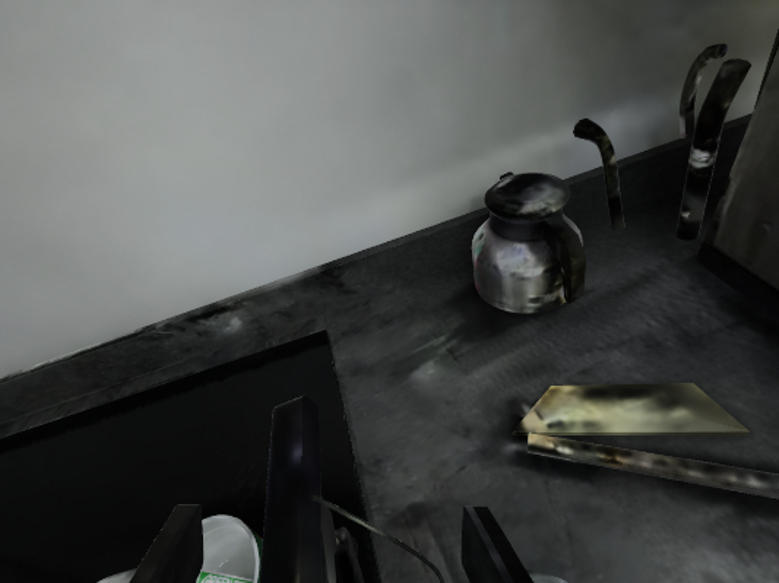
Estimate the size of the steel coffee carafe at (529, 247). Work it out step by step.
Actual size: about 21.8 cm
Endpoints: (529, 172), (529, 313)
Apparent size = 313 - 172 = 141 px
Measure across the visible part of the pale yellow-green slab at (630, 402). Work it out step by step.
Actual size: about 6.6 cm
Endpoints: (630, 384), (630, 435)
Apparent size = 435 - 384 = 51 px
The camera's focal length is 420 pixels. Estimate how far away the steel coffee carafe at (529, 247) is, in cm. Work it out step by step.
Distance from the camera = focal length * actual size / apparent size = 420 * 21.8 / 141 = 64.9 cm
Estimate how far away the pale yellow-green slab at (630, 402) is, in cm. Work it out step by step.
Distance from the camera = focal length * actual size / apparent size = 420 * 6.6 / 51 = 54.4 cm
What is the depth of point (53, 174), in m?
0.582
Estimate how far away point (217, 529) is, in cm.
50.3
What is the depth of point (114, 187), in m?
0.609
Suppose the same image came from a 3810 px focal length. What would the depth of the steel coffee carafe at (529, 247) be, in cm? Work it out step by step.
Distance from the camera = focal length * actual size / apparent size = 3810 * 21.8 / 141 = 589.1 cm
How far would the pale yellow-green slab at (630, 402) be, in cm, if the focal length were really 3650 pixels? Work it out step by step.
Distance from the camera = focal length * actual size / apparent size = 3650 * 6.6 / 51 = 472.4 cm
